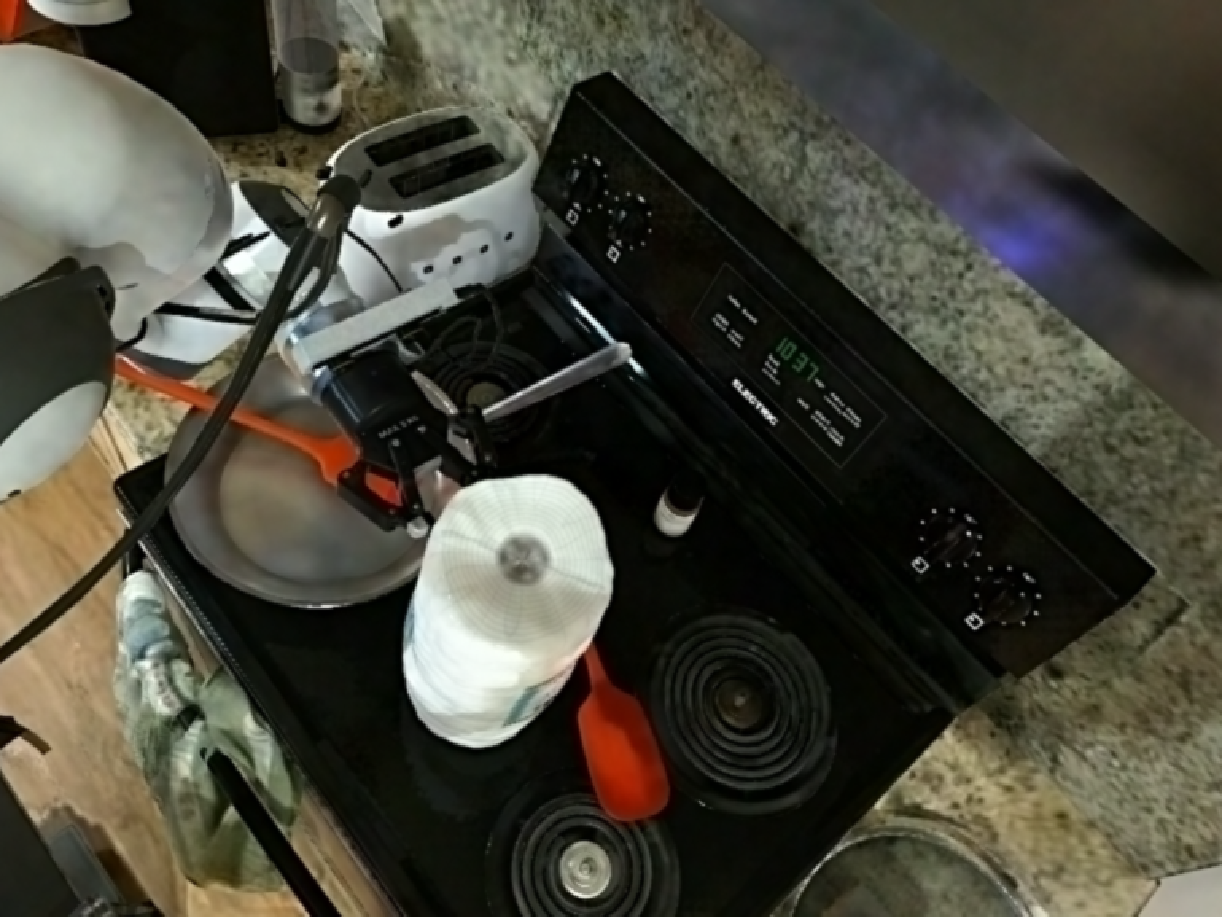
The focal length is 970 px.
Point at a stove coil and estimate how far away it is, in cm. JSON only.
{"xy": [756, 737], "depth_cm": 99.2}
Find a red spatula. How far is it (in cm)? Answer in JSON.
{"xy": [614, 768], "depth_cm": 94.7}
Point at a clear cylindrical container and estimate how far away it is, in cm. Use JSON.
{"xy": [312, 91], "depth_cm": 134.9}
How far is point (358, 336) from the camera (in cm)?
74.0
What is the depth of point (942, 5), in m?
0.31
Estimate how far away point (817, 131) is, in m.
0.90
